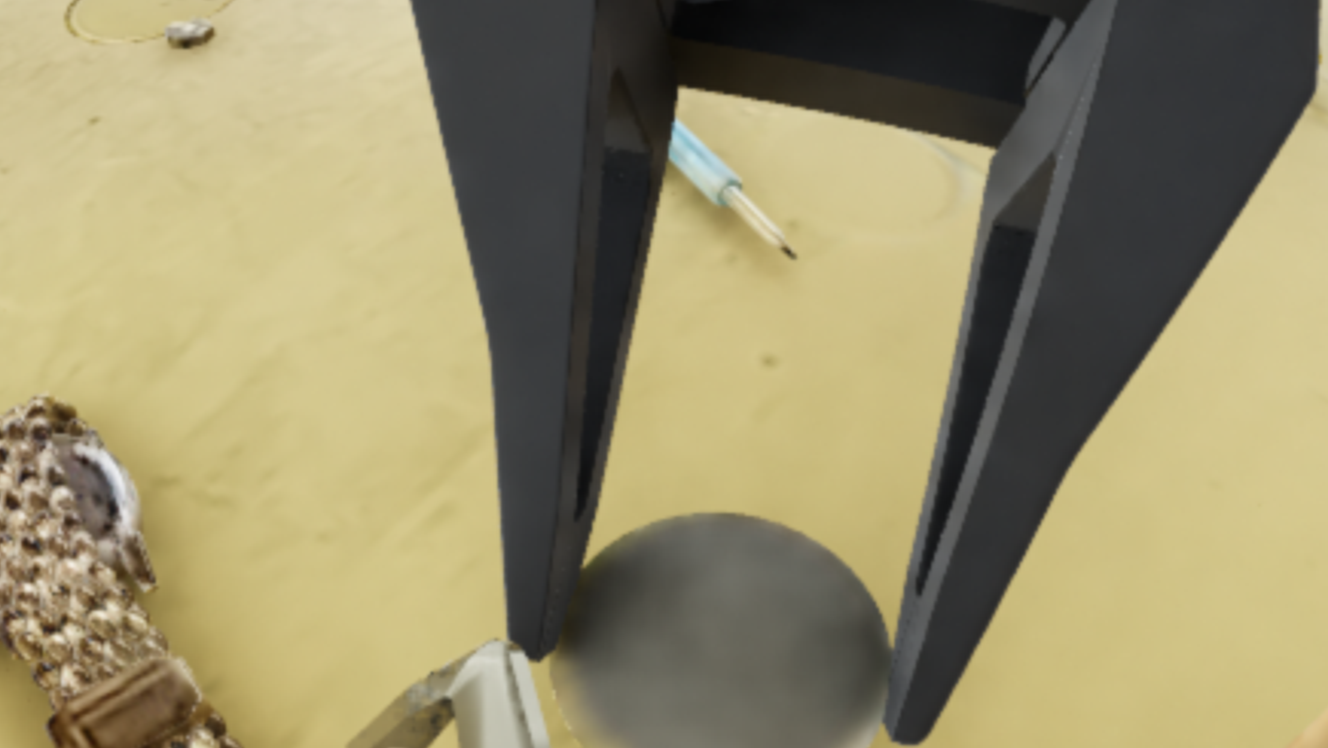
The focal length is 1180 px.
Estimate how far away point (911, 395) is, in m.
0.193
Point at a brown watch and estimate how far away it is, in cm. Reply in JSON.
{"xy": [25, 581], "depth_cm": 15.5}
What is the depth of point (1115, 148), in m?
0.087
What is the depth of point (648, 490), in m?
0.181
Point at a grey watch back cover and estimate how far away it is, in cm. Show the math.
Location: (783, 694)
Edge pixels: (568, 607), (882, 723)
Size in the image = √((882 - 568)² + (723 - 607)²) = 335 px
Actual size ≈ 3.7 cm
Distance from the camera = focal length × actual size / size in the image = 1180 × 3.7 / 335 = 13.0 cm
